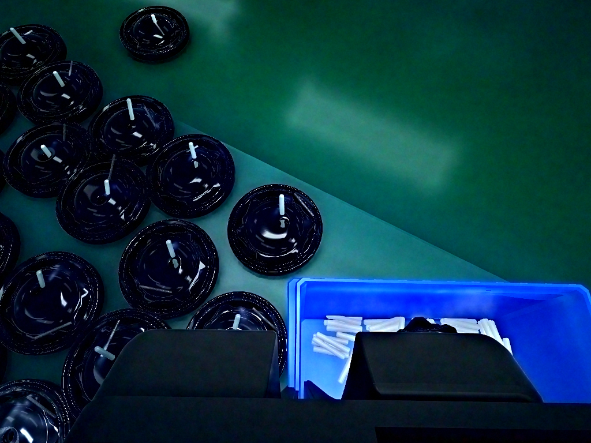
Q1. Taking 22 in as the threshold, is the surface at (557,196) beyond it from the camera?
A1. No

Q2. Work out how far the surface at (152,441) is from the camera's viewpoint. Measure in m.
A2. Roughly 0.033 m.

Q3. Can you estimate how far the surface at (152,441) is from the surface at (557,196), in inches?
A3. Estimated: 13.0 in.

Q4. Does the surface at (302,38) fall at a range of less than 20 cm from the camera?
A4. No

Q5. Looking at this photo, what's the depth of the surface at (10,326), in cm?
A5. Close to 21.2 cm.

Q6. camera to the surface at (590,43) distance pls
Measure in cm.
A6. 34.2 cm from the camera.

